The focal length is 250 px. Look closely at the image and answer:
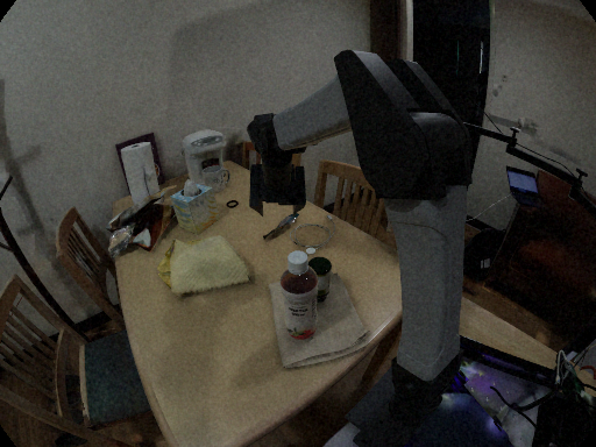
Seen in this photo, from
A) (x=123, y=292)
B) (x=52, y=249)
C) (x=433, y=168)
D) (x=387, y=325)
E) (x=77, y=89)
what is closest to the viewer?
(x=433, y=168)

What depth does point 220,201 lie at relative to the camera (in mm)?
1000

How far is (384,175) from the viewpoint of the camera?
0.568ft

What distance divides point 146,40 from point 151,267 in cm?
110.2

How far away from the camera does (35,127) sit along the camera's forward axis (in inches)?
24.96

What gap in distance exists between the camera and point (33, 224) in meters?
0.775

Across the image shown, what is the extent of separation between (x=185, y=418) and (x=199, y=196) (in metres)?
0.646

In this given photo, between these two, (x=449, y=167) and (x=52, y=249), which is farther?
(x=52, y=249)

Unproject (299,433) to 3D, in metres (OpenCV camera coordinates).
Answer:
(0.008, 0.937, 0.827)

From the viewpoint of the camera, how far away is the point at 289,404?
36.0 centimetres

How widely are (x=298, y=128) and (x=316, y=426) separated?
117.9 cm

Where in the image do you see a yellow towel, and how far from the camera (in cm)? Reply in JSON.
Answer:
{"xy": [212, 263], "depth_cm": 61.9}

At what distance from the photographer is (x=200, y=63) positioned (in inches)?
42.38

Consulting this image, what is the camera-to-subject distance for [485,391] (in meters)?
0.295

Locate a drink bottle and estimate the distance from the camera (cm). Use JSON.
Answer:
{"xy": [295, 310], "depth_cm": 40.3}

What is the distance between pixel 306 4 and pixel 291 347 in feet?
6.316

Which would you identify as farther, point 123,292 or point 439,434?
point 123,292

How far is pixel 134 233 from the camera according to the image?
2.414ft

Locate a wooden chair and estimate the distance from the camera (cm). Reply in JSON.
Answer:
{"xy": [103, 363], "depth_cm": 61.6}

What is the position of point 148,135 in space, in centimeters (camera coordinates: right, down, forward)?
(-76.7, -45.0, 105.6)
